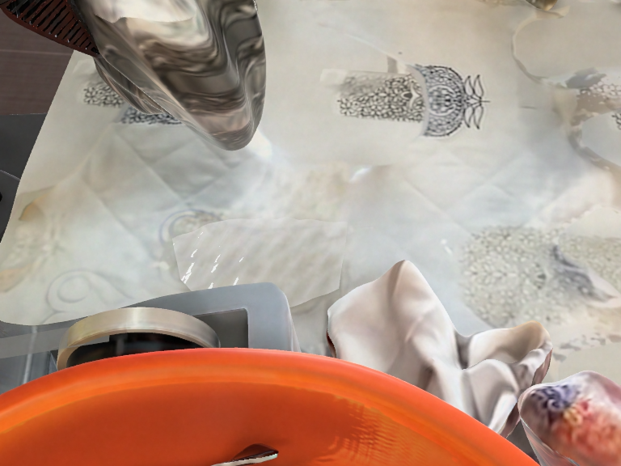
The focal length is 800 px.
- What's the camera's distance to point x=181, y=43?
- 0.339 m.
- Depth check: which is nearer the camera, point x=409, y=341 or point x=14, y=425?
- Point x=14, y=425.
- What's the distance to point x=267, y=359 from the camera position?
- 0.382 m.
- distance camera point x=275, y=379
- 0.380 m.
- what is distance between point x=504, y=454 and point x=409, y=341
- 0.125 m.
